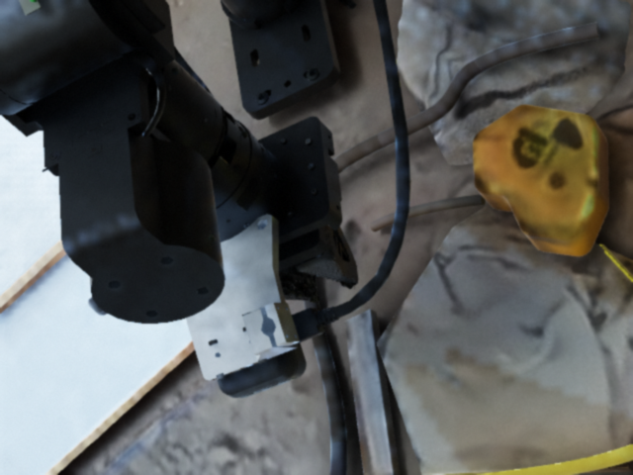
1. how far away is the thin grey offcut seen at (379,430) from the camera in this shot
I need it in inches.
28.5 inches
2. Tell me how far into the scene pixel (353,349) sits, measured from the camera. I need it in inches.
29.7 inches
3. If you measured from the camera, would pixel (350,252) or pixel (226,171) be closer?
Pixel (226,171)
4. Tell me the distance from the viewpoint to pixel (603,262). I need it in inches.
27.7 inches
5. Give the depth of pixel (43,458) relative to the camera. I need it in inches.
32.3 inches
6. How far does the camera sit from pixel (611,176), in inches?
28.7 inches
7. i need the depth for pixel (199,34)
I need it in inches.
37.7 inches
8. How far is pixel (611,176) located from the thin grey offcut seen at (379,430), in inches?
7.7 inches
